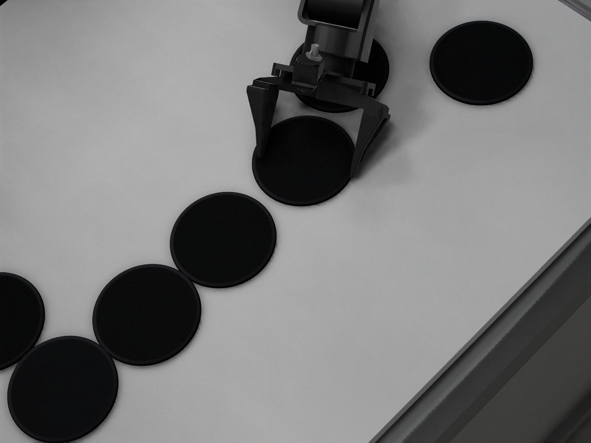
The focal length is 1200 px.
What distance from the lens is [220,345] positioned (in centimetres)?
120.1

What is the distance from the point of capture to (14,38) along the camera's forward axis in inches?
55.89

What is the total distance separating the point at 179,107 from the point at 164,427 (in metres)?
0.373

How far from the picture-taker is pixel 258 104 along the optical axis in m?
1.255

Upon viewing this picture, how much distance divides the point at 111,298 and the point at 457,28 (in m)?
0.488

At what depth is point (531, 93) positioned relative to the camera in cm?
130.1

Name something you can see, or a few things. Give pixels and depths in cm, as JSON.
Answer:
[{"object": "black coaster", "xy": [298, 146], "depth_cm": 129.7}]

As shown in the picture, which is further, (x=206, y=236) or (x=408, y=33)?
(x=408, y=33)

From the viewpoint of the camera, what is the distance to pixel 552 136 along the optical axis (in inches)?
50.07

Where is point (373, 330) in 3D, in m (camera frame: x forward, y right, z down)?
(1.190, 0.078, 0.108)

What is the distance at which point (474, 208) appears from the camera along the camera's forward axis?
4.074 ft

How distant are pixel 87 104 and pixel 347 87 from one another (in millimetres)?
317

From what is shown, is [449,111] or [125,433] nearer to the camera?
[125,433]

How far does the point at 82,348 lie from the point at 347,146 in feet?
1.152

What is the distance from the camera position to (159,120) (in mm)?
1340

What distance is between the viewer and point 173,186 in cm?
129.7

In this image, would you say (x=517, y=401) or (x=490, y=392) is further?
(x=517, y=401)

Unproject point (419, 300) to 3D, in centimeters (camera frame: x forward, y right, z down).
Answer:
(120.0, 12.3, 7.9)
